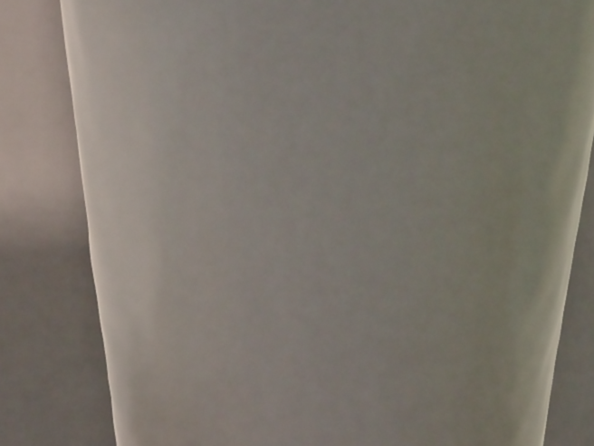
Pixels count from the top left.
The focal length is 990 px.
Input: distance from camera to the point at (195,182) in millimetres? Number only.
Output: 63
Input: At what distance from the camera does the point at (573,87) appear in millimetres? Number only.
Output: 64
Input: Checking: how far is the point at (93,232) from my camera right now in millimetres? Number only.
Output: 76
Input: Range to the point at (158,241) in millimetres? Number only.
Output: 68
Input: Camera distance of the point at (231,192) in millimetres? Number only.
Output: 62
Input: Depth of the point at (301,230) from the viewer in millimetres? Number only.
Output: 63
Input: Camera distance of the point at (375,183) in millimetres? Number only.
Output: 61
